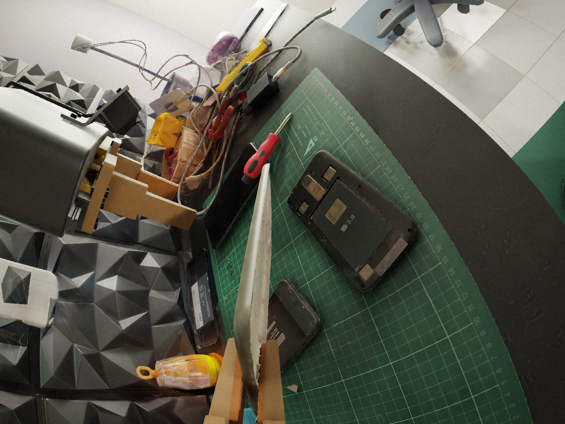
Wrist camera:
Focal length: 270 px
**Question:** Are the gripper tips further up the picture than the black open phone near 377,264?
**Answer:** No.

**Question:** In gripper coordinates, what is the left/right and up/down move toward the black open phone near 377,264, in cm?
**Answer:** Aligning the claw with the black open phone near 377,264 in the gripper's frame takes 9 cm to the right and 3 cm down.

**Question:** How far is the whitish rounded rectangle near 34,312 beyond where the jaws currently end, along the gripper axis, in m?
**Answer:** Depth-wise, along the approach, the whitish rounded rectangle near 34,312 lies in front of the fingers by 0.08 m.

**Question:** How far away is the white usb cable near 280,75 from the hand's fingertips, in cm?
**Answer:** Distance from the claw tips to the white usb cable near 280,75 is estimated at 37 cm.

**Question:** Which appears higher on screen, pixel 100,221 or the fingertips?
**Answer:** Pixel 100,221 is higher in the image.

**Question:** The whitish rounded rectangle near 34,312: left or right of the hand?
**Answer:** With respect to the fingers, the whitish rounded rectangle near 34,312 is located on the left.

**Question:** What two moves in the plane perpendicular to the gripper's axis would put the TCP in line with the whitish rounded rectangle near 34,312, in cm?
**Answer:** Aligning the claw with the whitish rounded rectangle near 34,312 in gripper coordinates takes 32 cm to the left and 13 cm down.

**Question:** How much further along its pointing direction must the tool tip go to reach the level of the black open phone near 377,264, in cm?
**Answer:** Along where the gripper points, the separation between its tips and the black open phone near 377,264 is 9 cm.

